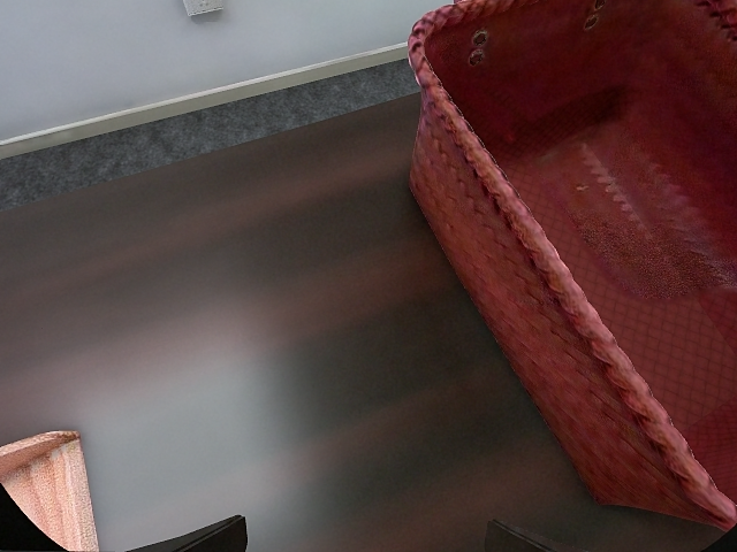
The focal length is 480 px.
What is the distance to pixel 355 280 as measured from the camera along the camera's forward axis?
44.2 cm

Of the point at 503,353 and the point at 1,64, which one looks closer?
the point at 503,353

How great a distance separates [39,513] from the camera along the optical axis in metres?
0.348

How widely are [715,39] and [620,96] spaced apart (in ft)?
0.370

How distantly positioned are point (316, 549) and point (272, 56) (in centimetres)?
140.8

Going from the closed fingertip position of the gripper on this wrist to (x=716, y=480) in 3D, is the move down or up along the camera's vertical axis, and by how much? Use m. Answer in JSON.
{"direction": "down", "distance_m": 0.052}

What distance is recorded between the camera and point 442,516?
0.357 metres

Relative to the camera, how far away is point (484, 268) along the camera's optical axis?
36.2 cm

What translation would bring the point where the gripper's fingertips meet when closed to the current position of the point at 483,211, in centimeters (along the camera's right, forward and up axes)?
(7.7, 16.8, 12.2)

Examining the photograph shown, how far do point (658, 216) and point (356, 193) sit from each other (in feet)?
0.986

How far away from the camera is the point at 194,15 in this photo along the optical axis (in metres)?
1.243

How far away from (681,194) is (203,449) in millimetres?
482

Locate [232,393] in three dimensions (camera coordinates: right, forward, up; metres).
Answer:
(-0.113, 0.394, -0.098)

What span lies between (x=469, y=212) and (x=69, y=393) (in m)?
0.352

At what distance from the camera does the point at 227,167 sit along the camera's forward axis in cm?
49.6

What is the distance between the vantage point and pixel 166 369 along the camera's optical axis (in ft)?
1.317

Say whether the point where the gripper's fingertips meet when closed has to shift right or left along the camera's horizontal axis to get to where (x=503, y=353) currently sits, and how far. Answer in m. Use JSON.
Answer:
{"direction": "right", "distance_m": 0.118}

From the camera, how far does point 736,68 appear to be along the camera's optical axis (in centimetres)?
36.3

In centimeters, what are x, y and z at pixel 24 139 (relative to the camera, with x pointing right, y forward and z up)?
(-98.3, 136.1, 39.0)

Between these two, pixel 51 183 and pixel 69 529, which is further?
pixel 51 183

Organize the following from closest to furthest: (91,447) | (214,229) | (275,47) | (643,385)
1. (643,385)
2. (91,447)
3. (214,229)
4. (275,47)

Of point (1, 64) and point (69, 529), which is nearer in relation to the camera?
point (69, 529)

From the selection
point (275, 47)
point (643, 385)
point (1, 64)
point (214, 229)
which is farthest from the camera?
point (275, 47)

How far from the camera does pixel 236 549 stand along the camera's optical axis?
0.444 feet

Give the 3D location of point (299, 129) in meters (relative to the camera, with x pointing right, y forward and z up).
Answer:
(-0.075, 0.521, 0.161)

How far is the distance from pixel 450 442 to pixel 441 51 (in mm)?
305

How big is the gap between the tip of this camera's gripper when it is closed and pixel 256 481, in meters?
0.246
